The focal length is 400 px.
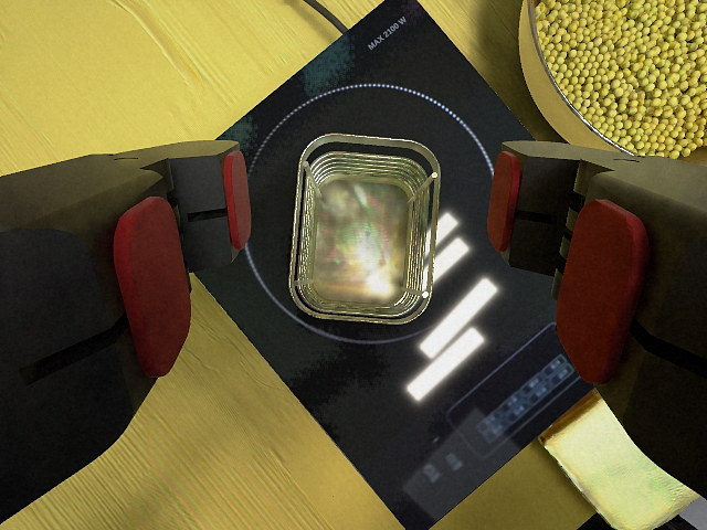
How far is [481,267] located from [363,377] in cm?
12.6

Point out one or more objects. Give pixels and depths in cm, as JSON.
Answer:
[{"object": "steel pot", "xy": [588, 134], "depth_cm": 30.9}, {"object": "wire basket", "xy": [375, 236], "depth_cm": 30.0}]

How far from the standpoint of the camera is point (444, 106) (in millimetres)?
315

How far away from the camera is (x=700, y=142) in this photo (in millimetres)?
350

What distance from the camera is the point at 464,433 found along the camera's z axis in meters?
0.310

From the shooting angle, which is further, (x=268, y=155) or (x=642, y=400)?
(x=268, y=155)

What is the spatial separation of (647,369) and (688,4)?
46.3cm

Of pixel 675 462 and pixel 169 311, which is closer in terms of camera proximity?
pixel 675 462

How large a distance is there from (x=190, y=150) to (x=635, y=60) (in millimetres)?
413

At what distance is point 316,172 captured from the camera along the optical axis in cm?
26.1

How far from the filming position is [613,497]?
32.5 cm

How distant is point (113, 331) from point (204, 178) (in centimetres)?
7.0

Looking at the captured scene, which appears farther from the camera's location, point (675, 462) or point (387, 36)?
point (387, 36)

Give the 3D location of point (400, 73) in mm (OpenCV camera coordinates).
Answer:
(37, -152, 316)

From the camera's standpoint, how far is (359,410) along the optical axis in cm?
31.0

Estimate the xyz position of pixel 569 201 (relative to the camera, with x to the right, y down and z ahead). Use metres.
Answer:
(0.066, -0.019, 0.121)

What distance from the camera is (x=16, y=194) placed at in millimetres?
69

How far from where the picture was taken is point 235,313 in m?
0.311
